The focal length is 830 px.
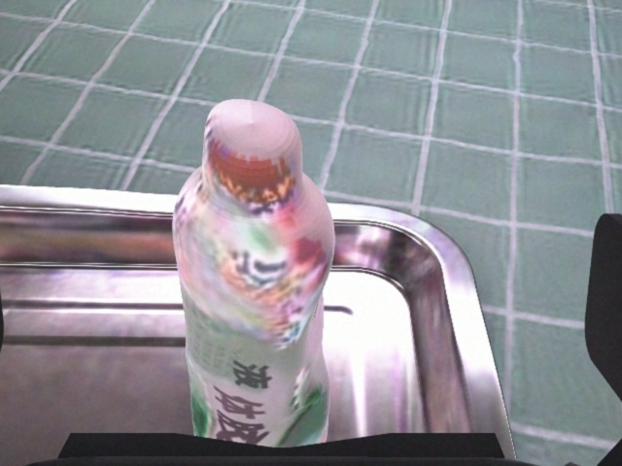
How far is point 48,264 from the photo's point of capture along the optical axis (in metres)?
0.297

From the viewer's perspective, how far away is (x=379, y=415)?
258mm

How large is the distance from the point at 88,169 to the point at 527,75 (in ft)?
0.704

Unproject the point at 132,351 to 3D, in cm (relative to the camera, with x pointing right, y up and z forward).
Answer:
(-5.8, -3.9, 27.1)

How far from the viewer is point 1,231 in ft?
0.947

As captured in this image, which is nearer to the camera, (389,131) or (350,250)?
(350,250)

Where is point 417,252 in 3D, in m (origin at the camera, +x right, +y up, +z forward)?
(0.038, -0.007, 0.295)

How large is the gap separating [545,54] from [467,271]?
186 millimetres

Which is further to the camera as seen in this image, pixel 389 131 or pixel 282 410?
pixel 389 131

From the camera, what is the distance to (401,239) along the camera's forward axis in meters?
0.299

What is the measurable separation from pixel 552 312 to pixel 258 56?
0.195 metres

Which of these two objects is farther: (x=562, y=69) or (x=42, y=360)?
(x=562, y=69)

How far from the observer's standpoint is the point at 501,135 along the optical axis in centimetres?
37.2

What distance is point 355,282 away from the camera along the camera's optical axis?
0.979 ft

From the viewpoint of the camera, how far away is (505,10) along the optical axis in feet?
1.489

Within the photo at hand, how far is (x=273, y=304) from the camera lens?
0.578 feet

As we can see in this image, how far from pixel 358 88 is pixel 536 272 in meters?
0.132

